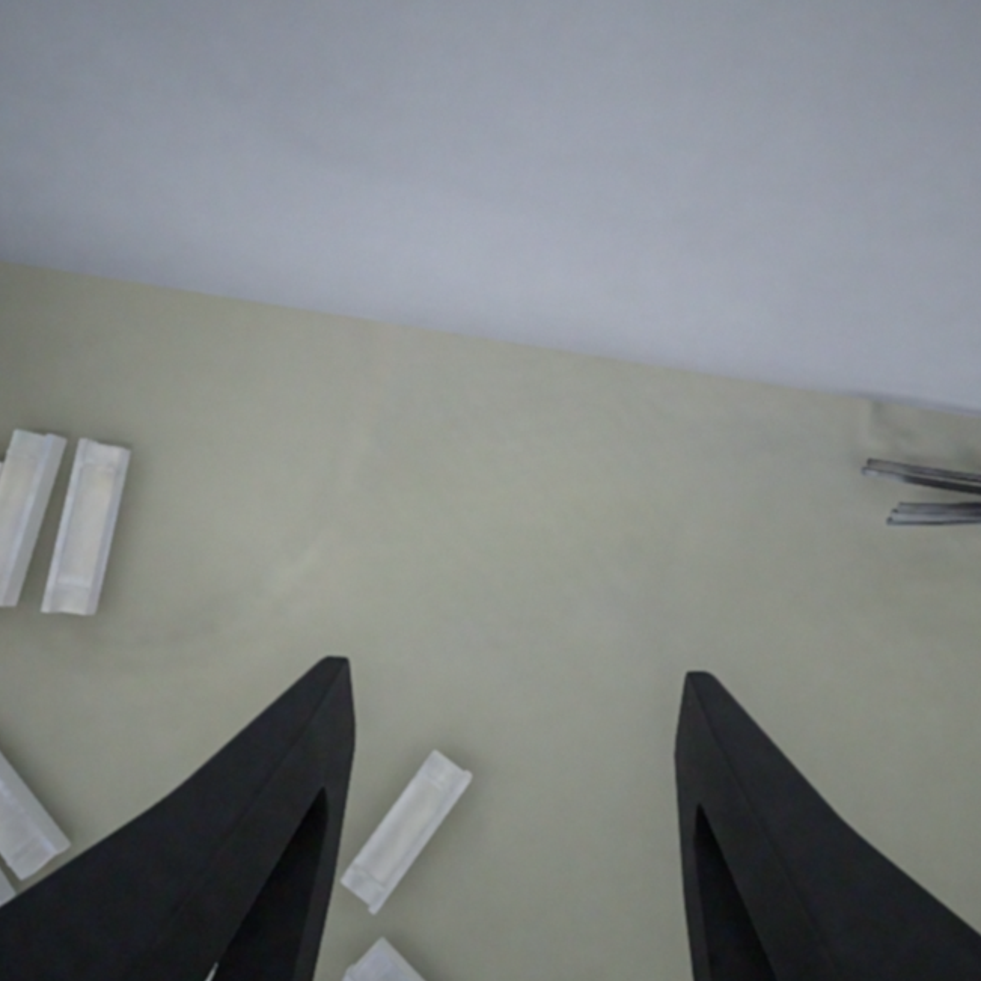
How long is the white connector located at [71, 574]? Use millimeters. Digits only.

30

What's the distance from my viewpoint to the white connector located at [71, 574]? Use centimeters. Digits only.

15.9

